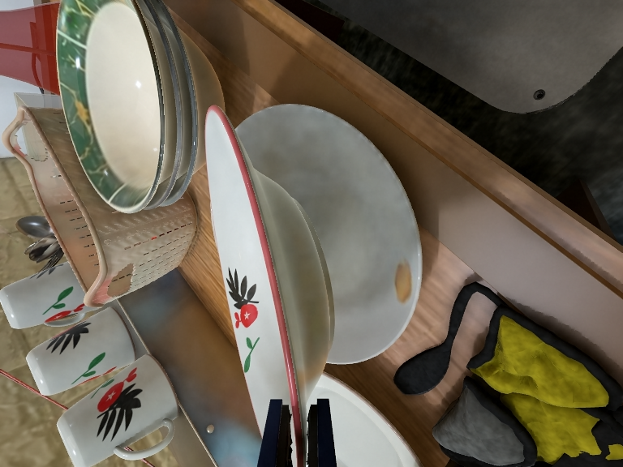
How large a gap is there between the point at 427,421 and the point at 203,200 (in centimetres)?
31.7

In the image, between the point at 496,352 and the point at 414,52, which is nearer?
the point at 496,352

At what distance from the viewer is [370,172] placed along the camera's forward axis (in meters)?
0.18

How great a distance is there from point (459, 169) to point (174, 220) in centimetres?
29.2

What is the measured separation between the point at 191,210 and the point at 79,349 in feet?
0.68

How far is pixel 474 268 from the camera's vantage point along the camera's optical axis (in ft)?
0.59

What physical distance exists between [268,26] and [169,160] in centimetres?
12.8

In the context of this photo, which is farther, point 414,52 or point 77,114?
point 414,52

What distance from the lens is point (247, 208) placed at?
210 mm

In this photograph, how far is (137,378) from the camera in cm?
32.0

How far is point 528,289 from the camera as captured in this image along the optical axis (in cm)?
16.4

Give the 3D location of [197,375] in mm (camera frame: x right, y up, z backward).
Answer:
(-139, -174, -363)

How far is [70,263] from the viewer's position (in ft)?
1.25

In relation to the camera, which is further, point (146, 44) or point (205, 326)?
point (205, 326)

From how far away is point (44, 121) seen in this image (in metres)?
0.31

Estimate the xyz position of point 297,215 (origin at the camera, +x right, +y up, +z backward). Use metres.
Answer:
(-0.006, 0.008, -0.134)

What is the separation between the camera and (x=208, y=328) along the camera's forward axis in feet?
1.34
